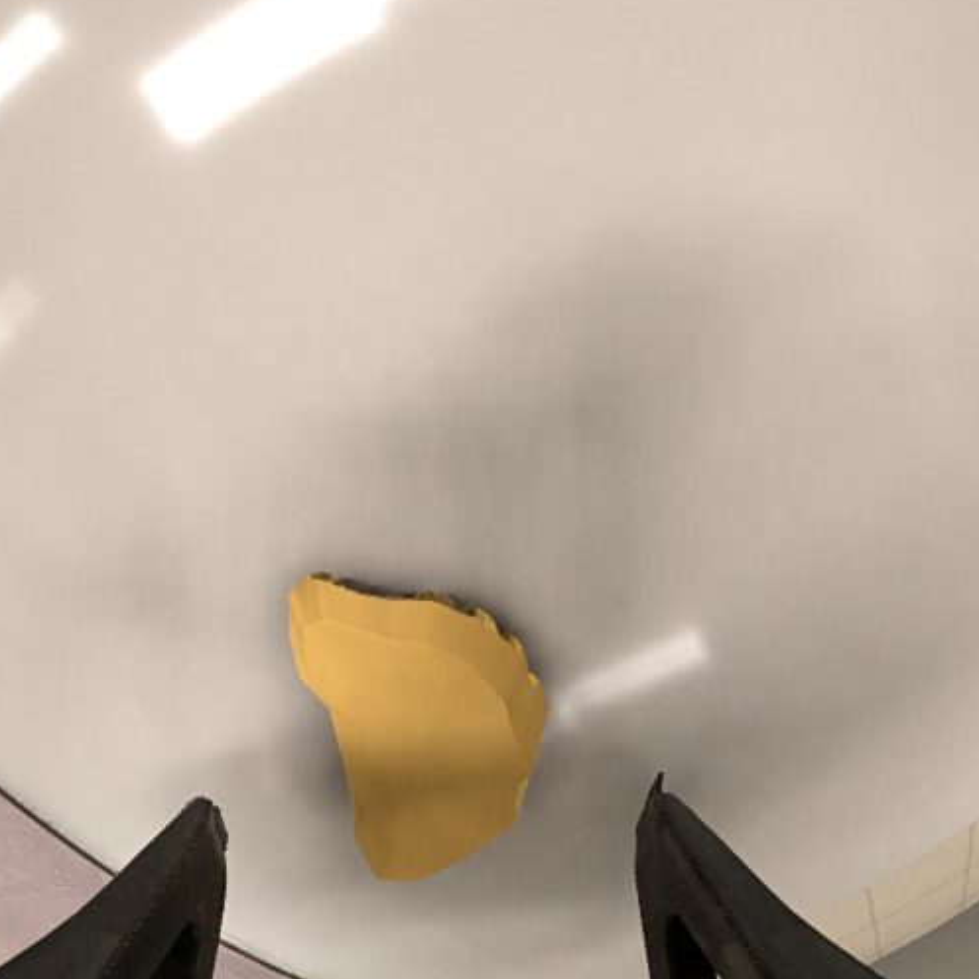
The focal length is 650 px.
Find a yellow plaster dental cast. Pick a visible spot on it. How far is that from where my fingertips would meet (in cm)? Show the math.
Where the fingertips would meet: at (432, 828), depth ≈ 9.6 cm
Yellow plaster dental cast: at (387, 674), depth ≈ 9.8 cm
Ahead = object depth - fingertip depth = 9.8 - 9.6 = 0.2 cm
Right of the fingertips ≈ -0.7 cm
Down from the fingertips ≈ -2.5 cm
Distance = √(ahead² + right² + down²) = √(0.2² + (-0.7)² + (-2.5)²) = 2.6 cm
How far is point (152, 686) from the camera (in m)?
0.115
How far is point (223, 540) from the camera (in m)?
0.099
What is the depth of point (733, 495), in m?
0.092
